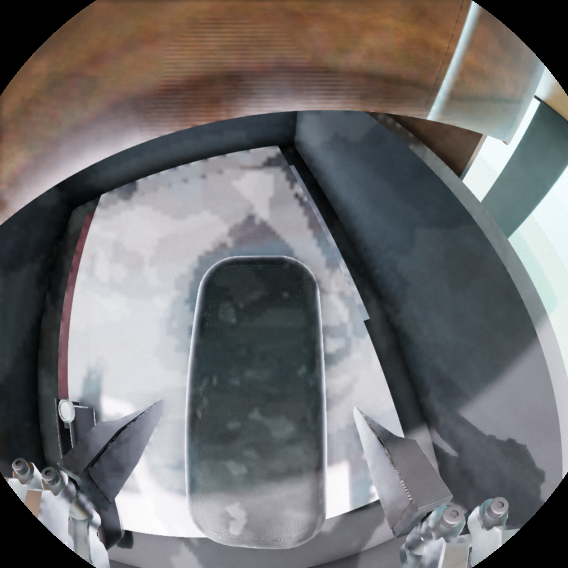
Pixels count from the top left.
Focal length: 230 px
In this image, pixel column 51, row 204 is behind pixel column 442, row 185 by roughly 9 cm.
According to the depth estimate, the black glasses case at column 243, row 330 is 10 cm from the camera.
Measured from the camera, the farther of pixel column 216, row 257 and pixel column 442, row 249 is pixel column 216, row 257.
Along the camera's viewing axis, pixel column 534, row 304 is 5 cm out.
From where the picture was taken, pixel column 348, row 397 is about 12 cm away.
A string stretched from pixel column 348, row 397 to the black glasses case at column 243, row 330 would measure 7 cm.
